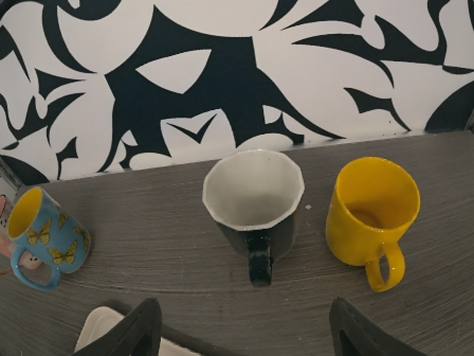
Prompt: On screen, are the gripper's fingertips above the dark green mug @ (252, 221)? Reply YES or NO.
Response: NO.

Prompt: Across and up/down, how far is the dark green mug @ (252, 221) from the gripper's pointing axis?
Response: To line the gripper up with the dark green mug @ (252, 221) in its own frame, it should move 0.007 m to the right and 0.072 m down.

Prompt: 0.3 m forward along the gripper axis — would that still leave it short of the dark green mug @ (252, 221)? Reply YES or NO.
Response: NO

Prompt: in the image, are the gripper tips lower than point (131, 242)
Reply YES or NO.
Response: YES.

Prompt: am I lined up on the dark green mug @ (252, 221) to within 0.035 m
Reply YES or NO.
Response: NO

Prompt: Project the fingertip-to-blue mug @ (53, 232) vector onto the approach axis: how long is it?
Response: Depth-wise, along the approach, the blue mug @ (53, 232) lies in front of the fingers by 0.123 m.

